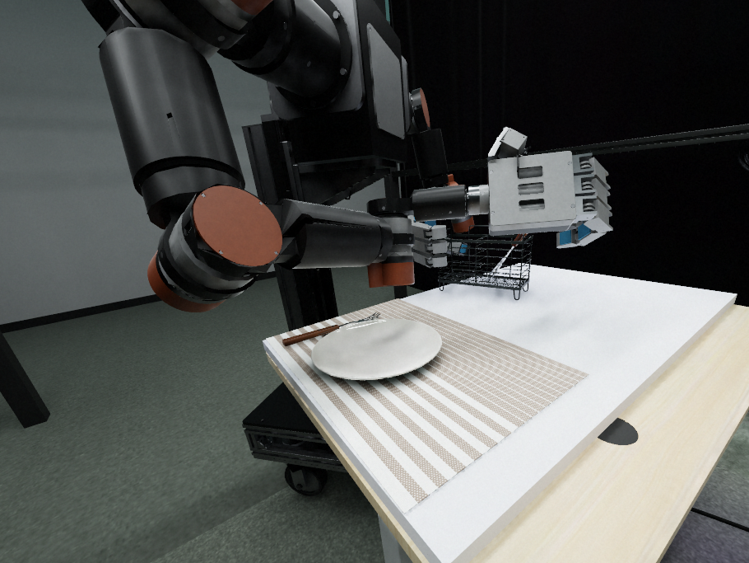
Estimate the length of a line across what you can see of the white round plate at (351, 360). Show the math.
Real size: about 19.9 cm
Edges: (311, 357), (441, 341)
Apparent size = sqrt((441 - 311)^2 + (357 - 341)^2) = 131 px
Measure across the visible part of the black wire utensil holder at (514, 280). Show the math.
Real size: about 20.3 cm
Edges: (448, 256), (530, 265)
Apparent size = sqrt((530 - 448)^2 + (265 - 256)^2) = 82 px
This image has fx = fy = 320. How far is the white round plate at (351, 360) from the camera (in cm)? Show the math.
Distance from the camera = focal length * real size / apparent size = 320 * 19.9 / 131 = 48.6 cm
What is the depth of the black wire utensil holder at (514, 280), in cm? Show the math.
Distance from the camera = focal length * real size / apparent size = 320 * 20.3 / 82 = 79.2 cm
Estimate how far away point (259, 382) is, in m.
1.82
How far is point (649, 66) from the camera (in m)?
1.18
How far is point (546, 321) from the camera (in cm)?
59.7
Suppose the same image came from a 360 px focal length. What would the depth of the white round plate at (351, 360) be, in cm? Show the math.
Distance from the camera = focal length * real size / apparent size = 360 * 19.9 / 131 = 54.7 cm
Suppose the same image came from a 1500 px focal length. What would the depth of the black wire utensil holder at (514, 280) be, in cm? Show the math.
Distance from the camera = focal length * real size / apparent size = 1500 * 20.3 / 82 = 371.3 cm
